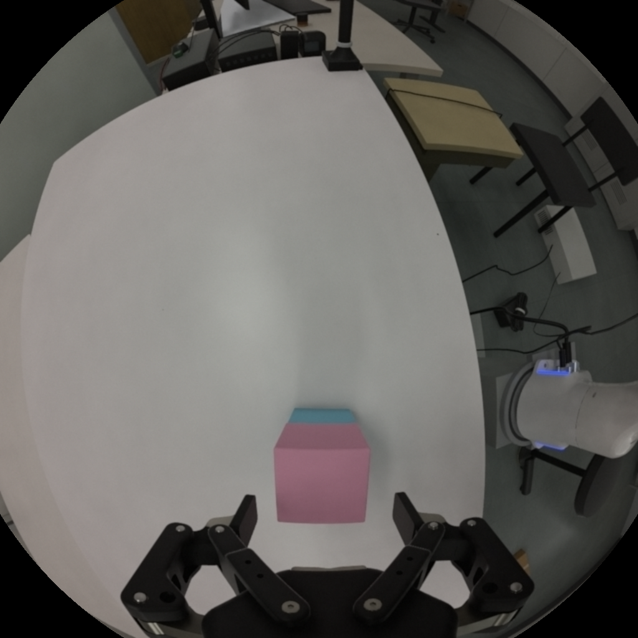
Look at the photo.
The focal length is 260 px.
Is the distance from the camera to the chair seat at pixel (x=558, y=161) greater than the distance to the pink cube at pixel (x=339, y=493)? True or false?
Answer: True.
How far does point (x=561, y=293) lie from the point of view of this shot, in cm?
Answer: The depth is 105.3 cm.
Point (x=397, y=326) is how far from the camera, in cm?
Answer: 27.5 cm.
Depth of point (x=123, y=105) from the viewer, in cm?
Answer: Approximately 53.7 cm.
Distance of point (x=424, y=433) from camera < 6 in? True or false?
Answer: False.
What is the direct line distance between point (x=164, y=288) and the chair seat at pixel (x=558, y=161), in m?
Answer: Around 1.488 m.
